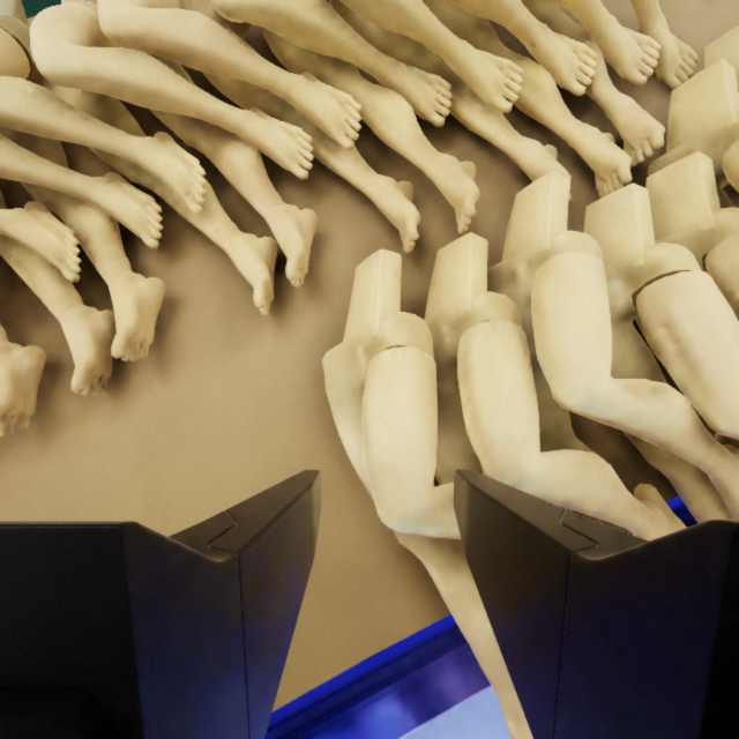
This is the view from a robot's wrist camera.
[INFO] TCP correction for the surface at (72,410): Left 0.138 meters; up 0.001 meters
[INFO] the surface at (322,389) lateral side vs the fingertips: Left
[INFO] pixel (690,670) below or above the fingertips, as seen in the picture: Below
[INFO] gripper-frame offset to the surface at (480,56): Right 0.047 meters; up 0.162 meters; forward 0.110 meters
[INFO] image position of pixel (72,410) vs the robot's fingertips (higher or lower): Higher
